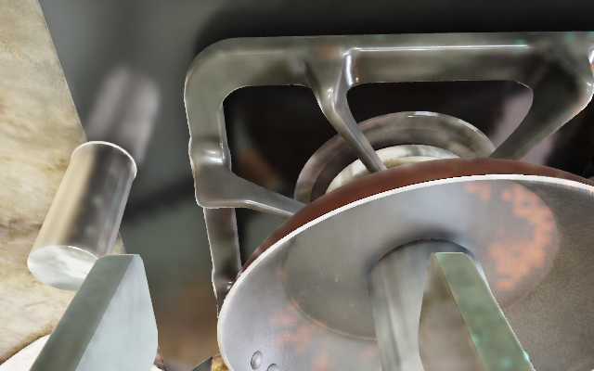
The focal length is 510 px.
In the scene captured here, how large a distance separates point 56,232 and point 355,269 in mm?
143

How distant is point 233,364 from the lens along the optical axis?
0.823 ft

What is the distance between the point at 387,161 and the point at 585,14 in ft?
0.370

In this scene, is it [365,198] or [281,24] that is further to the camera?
[281,24]

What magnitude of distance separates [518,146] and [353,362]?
0.164 metres

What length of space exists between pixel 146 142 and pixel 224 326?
0.356 ft

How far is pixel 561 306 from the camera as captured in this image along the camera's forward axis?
0.905 ft

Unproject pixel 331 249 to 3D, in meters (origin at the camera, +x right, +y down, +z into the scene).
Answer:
(0.017, 0.031, 0.251)

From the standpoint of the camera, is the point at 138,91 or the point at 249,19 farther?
the point at 138,91

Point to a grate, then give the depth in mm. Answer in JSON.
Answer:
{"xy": [566, 59], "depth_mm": 210}

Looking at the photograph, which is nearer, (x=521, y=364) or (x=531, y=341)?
(x=521, y=364)

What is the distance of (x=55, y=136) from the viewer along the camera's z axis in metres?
0.272

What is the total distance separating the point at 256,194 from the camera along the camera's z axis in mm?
238

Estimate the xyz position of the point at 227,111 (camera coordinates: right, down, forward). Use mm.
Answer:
(-36, -38, 264)

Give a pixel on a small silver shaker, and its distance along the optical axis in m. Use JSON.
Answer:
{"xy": [76, 227], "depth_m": 0.228}

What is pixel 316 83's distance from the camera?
0.657 feet

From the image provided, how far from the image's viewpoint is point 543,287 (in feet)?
0.913

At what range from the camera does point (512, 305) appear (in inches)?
11.50

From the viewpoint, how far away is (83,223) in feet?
0.757
